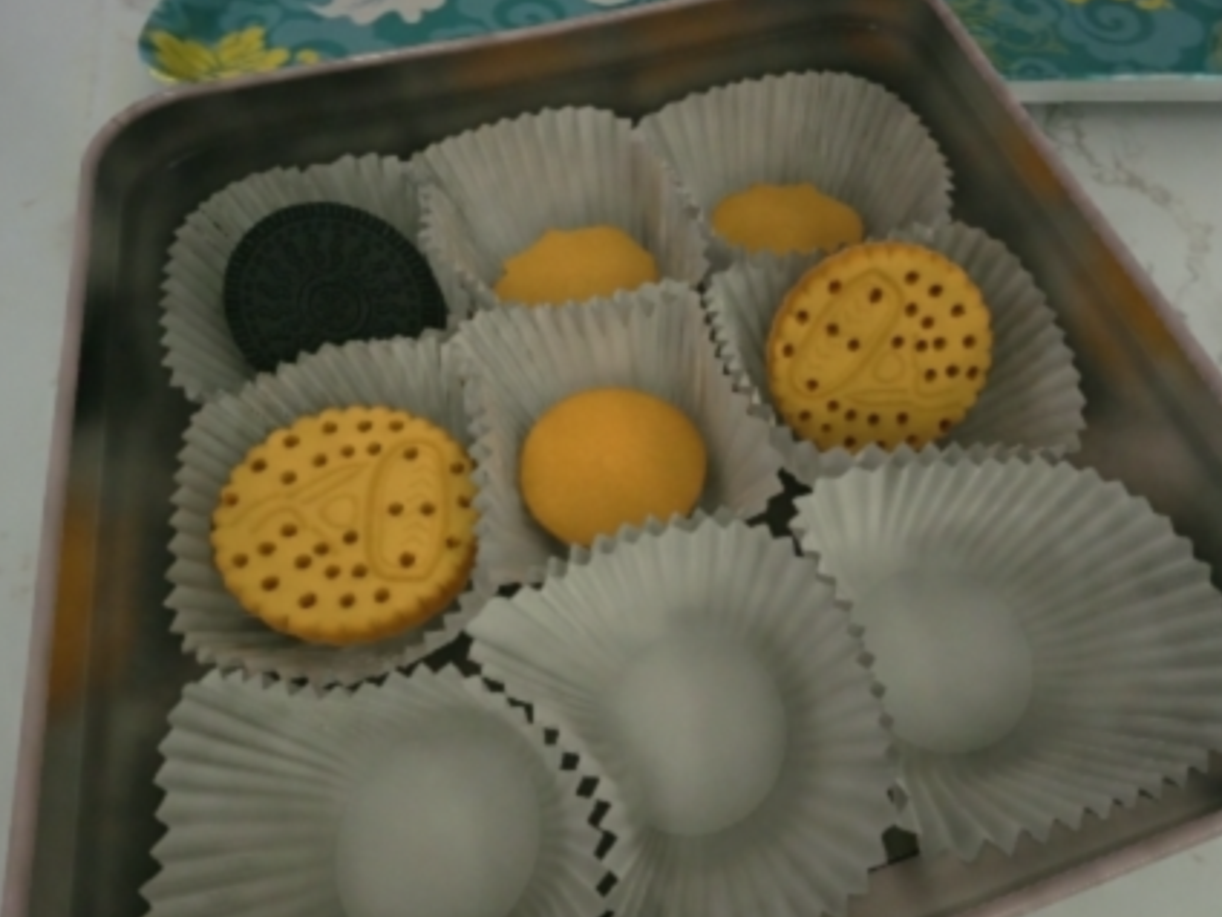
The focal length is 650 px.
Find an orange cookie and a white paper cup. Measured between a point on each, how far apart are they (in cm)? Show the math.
Orange cookie: at (315, 529), depth ≈ 12.1 cm
White paper cup: at (315, 898), depth ≈ 12.1 cm
Difference in the image plane ≈ 6.9 cm
Depth difference = 12.1 - 12.1 = 0.0 cm
Distance = √(difference in the image plane² + depth difference²) = √(6.9² + 0.0²) = 6.9 cm
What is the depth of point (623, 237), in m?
0.173
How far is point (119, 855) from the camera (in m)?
0.093
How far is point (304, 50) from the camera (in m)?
0.223
